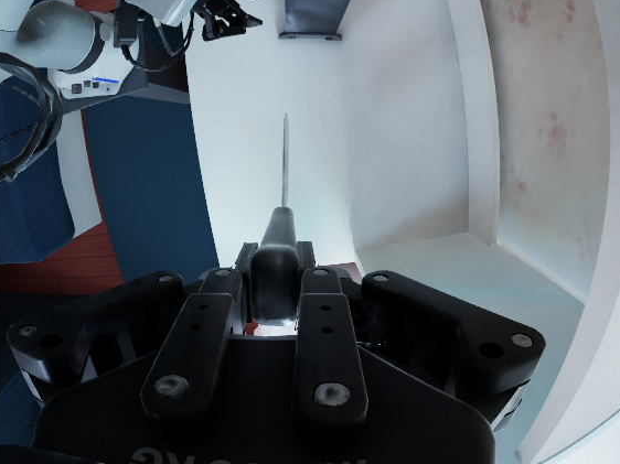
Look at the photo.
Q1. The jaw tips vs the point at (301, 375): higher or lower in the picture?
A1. higher

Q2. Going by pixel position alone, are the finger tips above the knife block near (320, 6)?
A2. no

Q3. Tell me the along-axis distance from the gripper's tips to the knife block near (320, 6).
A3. 28.7 cm

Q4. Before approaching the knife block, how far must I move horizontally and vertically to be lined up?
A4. right by 4.7 cm, up by 26.0 cm

